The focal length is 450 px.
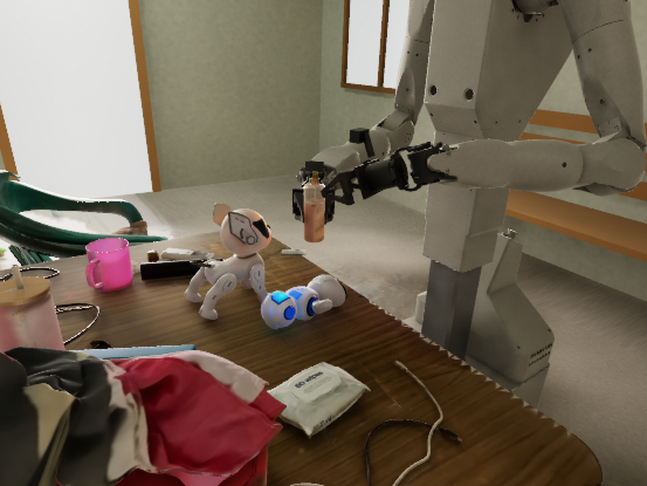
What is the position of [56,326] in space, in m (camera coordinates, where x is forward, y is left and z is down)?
(0.637, 0.371, 0.116)

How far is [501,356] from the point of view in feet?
4.747

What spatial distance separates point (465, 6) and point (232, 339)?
3.032 feet

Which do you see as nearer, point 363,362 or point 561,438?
point 561,438

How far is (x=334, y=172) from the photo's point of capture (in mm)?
1192

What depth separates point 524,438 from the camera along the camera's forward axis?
0.621 meters

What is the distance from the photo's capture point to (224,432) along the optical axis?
1.452ft

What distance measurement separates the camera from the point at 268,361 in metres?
0.773

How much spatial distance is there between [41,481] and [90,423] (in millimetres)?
58

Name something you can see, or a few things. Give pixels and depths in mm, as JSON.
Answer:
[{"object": "white wet wipes pack", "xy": [323, 404], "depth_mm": 627}, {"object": "green plastic chair", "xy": [34, 238], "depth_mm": 1178}, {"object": "pink bottle", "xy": [315, 230], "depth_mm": 1015}, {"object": "white robot dog toy", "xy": [245, 261], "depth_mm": 920}, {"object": "pink plastic mug", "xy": [109, 269], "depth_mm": 963}]

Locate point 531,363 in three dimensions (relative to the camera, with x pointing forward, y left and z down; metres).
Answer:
(1.432, -0.681, 0.394)

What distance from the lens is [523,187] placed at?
88.2 centimetres

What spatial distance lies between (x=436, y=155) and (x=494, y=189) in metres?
0.517

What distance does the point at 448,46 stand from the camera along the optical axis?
1128mm

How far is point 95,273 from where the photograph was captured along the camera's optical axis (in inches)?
38.10

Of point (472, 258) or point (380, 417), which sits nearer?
point (380, 417)

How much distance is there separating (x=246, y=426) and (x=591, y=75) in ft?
3.188

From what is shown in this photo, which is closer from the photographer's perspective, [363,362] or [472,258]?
[363,362]
